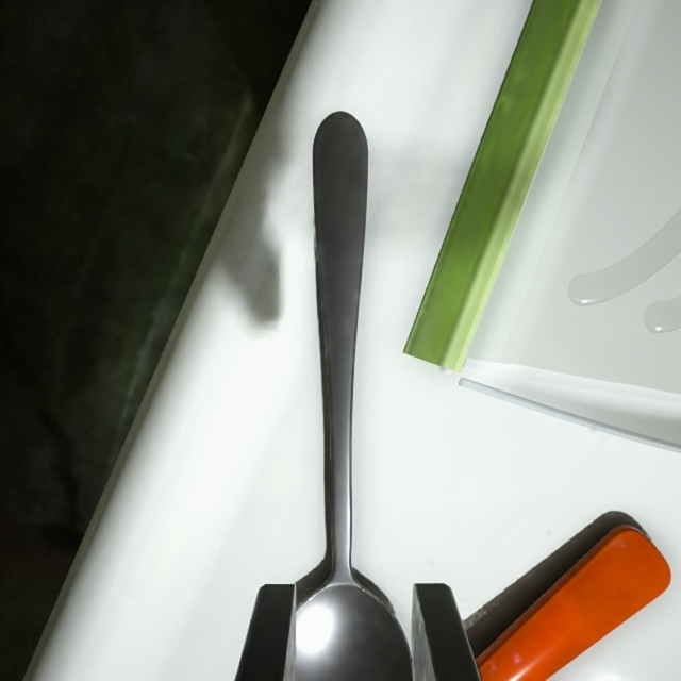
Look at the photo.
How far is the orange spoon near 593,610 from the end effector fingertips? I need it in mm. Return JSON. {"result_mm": 94}
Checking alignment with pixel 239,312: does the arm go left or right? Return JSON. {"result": "left"}
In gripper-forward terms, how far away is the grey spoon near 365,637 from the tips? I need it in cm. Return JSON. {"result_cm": 6.5}
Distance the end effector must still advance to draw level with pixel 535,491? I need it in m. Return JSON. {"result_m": 0.068}
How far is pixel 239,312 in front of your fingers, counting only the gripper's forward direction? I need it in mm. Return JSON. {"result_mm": 66}
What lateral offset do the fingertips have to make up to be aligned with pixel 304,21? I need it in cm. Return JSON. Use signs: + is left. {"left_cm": 1.2}
